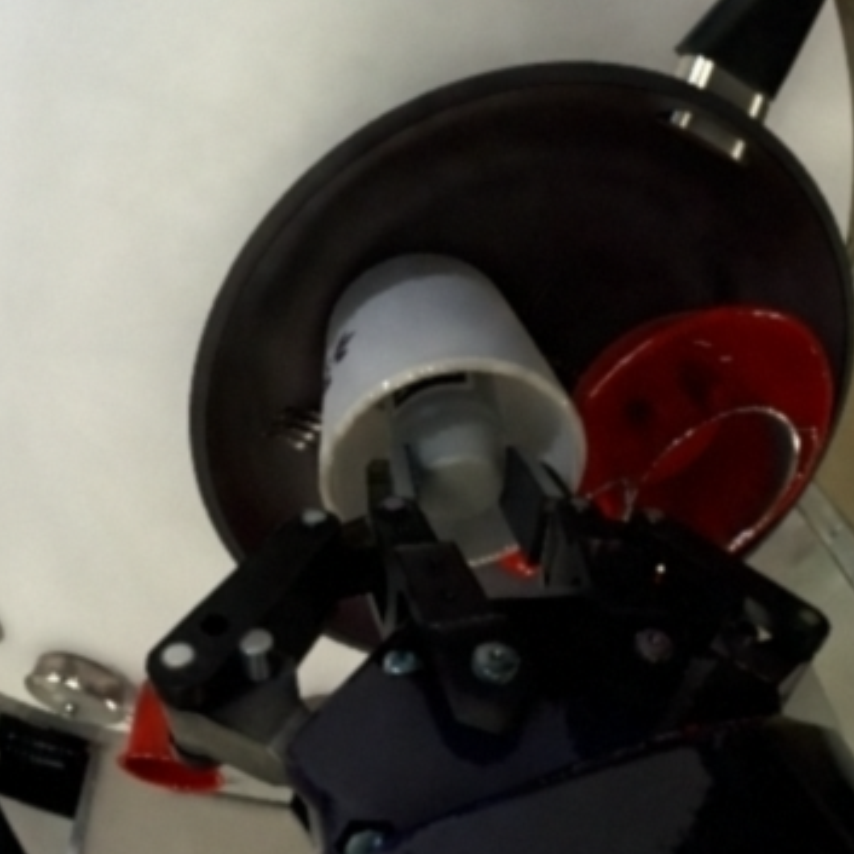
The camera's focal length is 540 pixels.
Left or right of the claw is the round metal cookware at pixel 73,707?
left
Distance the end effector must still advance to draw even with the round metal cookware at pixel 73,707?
4.7 in
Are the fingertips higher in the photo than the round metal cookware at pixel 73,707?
yes
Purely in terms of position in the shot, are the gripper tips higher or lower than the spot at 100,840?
higher
